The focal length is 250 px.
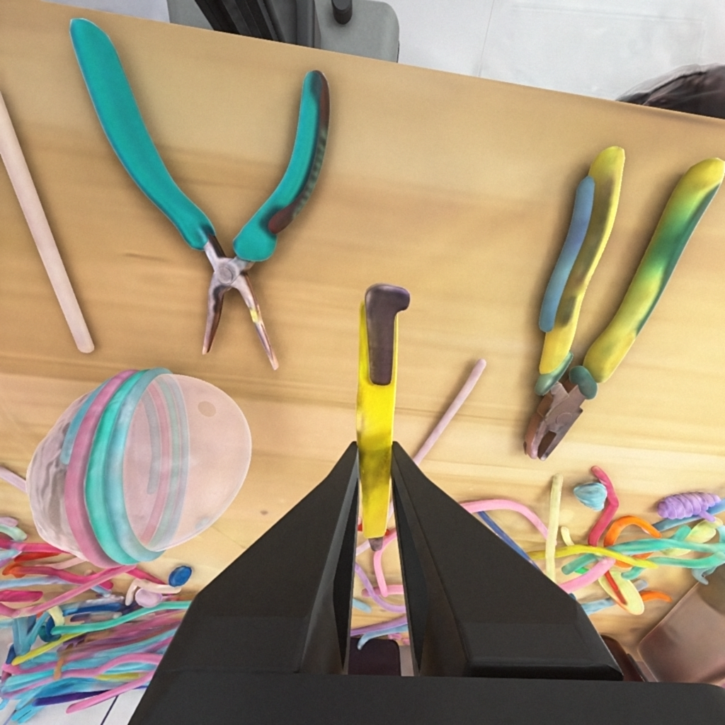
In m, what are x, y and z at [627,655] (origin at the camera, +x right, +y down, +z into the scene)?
(0.355, 0.393, 0.328)

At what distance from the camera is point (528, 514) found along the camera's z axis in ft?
0.773

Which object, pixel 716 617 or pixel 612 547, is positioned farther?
pixel 716 617

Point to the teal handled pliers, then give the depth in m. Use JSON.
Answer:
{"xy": [130, 137], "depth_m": 0.119}

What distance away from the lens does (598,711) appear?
2.7 centimetres

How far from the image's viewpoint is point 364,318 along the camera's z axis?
0.079 meters

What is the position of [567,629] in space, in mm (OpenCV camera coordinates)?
(27, 35, 32)

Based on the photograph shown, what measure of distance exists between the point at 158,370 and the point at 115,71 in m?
0.145

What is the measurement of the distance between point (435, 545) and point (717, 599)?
0.502 meters

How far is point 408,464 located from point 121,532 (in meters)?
0.130

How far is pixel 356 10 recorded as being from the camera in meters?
0.481

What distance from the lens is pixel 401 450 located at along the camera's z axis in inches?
3.73

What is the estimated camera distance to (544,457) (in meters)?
0.202

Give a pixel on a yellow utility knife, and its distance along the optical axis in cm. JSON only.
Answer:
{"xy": [372, 398], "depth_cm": 9.0}

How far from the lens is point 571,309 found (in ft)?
0.494

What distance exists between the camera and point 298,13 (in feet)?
1.391

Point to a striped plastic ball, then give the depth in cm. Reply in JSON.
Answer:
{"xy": [134, 467], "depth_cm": 11.1}

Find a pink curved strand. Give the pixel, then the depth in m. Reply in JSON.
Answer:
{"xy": [495, 505], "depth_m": 0.230}

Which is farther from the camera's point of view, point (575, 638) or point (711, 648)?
point (711, 648)

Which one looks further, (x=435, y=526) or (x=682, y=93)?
(x=682, y=93)

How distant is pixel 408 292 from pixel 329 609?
76mm
